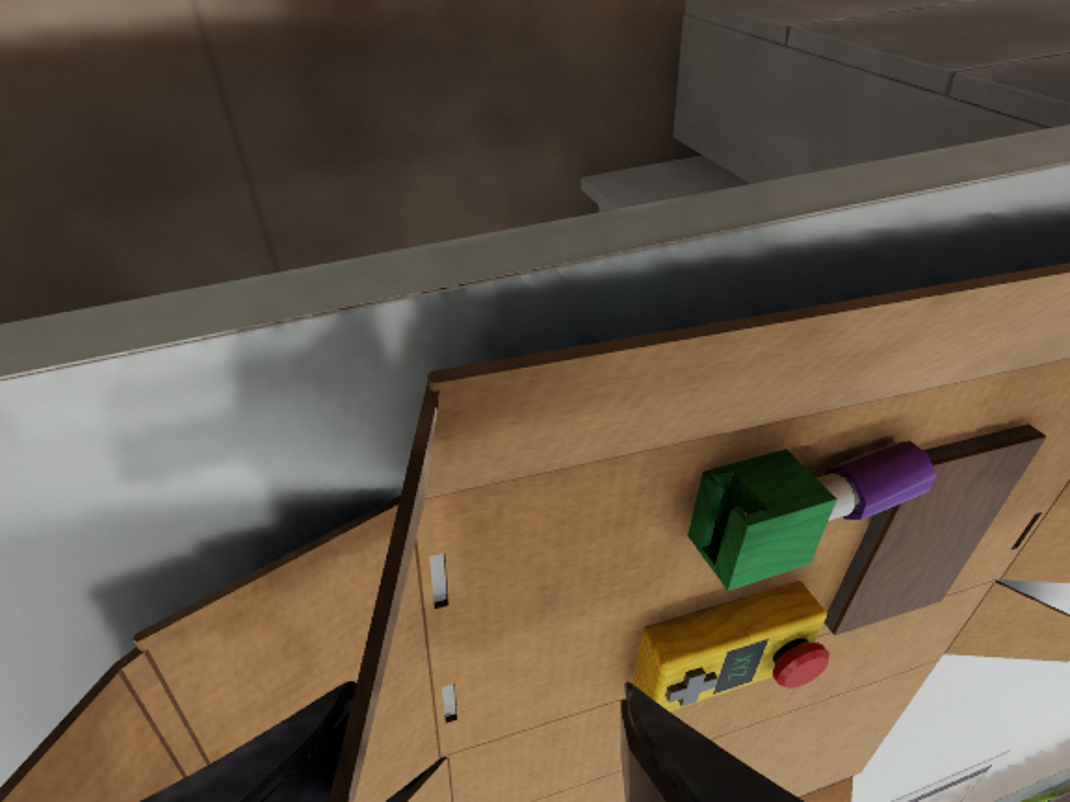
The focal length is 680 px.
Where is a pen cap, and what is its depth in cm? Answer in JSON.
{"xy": [898, 463], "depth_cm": 22.3}
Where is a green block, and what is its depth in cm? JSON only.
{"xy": [760, 539], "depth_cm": 20.0}
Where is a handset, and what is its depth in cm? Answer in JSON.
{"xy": [736, 635], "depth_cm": 25.3}
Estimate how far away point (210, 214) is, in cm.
83.9
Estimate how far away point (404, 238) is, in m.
0.937
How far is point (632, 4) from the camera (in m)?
0.851
